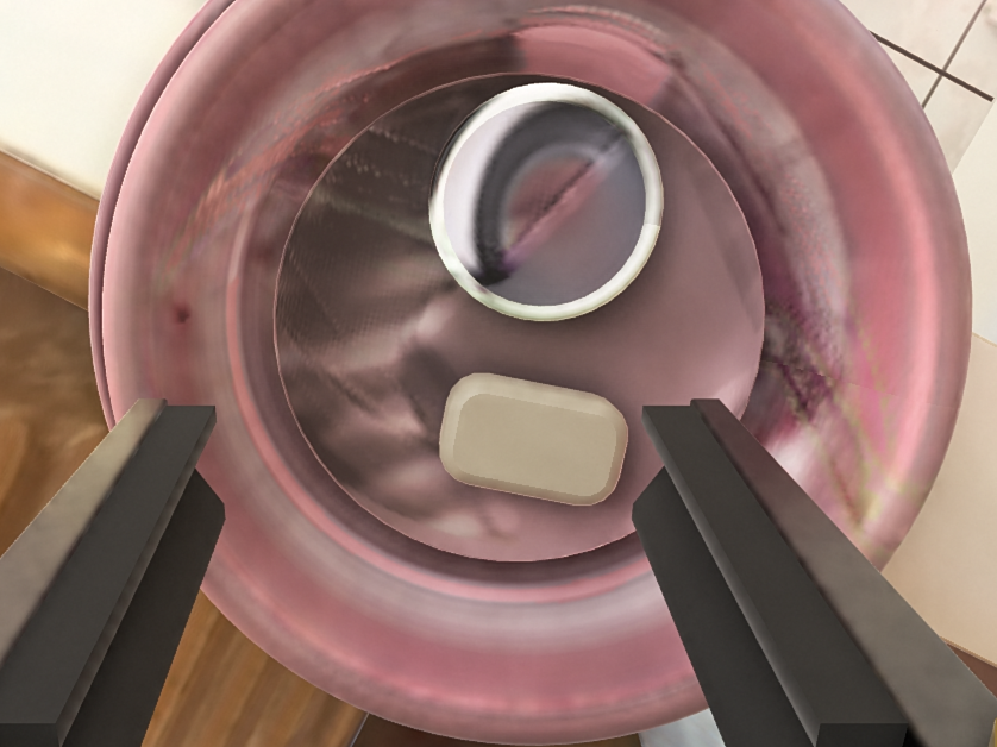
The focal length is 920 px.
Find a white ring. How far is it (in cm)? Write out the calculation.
Pixel: (582, 180)
Edges: (492, 309), (599, 95)
Span in the image = sqrt((599 - 492)^2 + (309 - 95)^2) = 239 px
Physical span ≈ 4.8 cm
Depth = focal length * physical span / span in the image = 920 * 4.8 / 239 = 18.5 cm
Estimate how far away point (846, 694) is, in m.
0.082
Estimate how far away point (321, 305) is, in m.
0.209
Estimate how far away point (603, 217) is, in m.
0.192
